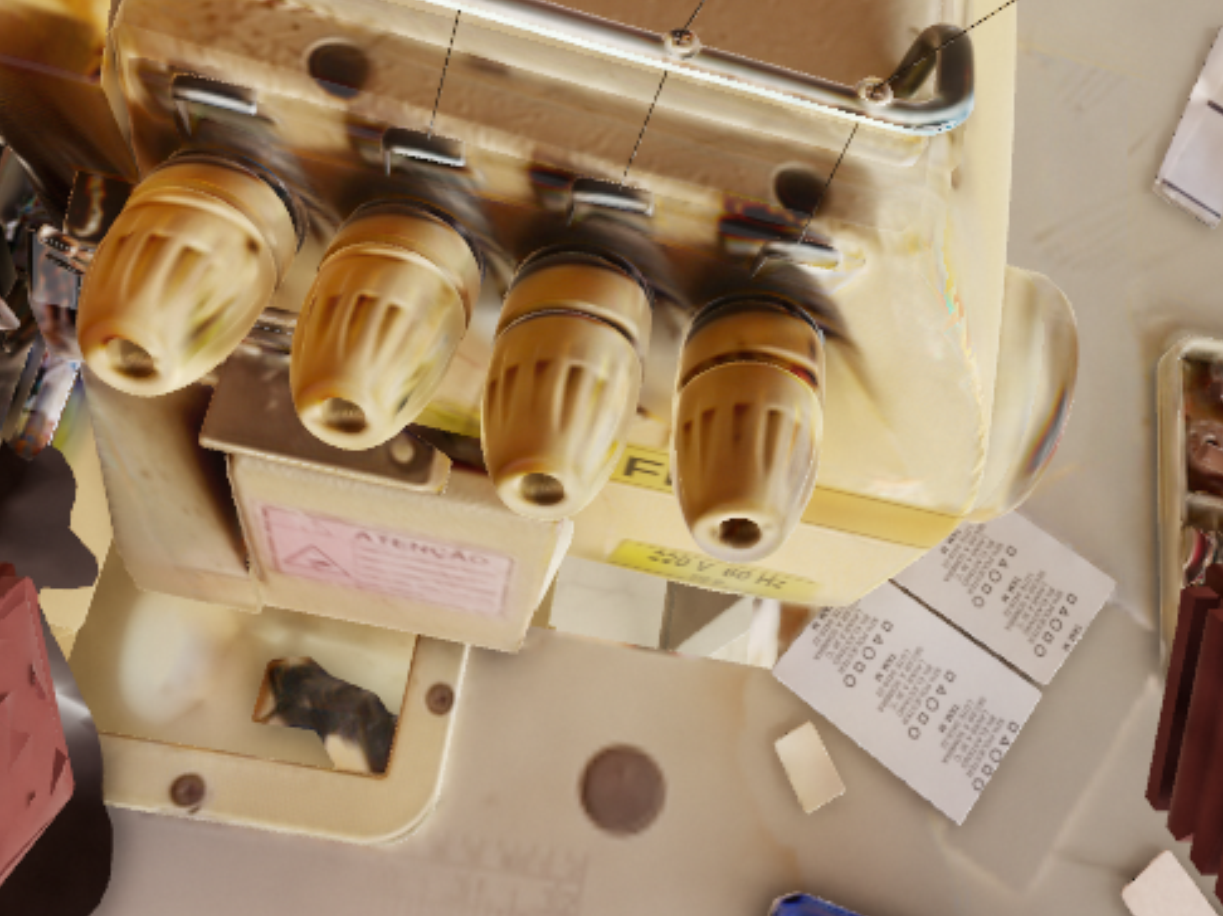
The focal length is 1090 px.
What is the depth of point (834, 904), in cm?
32.2
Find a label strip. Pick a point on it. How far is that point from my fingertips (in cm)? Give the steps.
Where the fingertips would meet: pixel (610, 686), depth ≈ 9.3 cm
Label strip: pixel (884, 642), depth ≈ 35.8 cm
Forward = object depth − fingertip depth = 35.8 − 9.3 = 26.5 cm
Right of the fingertips ≈ 8.3 cm
Down from the fingertips ≈ 3.6 cm
Straight-line distance = √(forward² + right² + down²) = √(26.5² + 8.3² + 3.6²) = 28.0 cm
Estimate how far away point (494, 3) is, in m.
0.135
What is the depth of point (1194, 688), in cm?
8.6
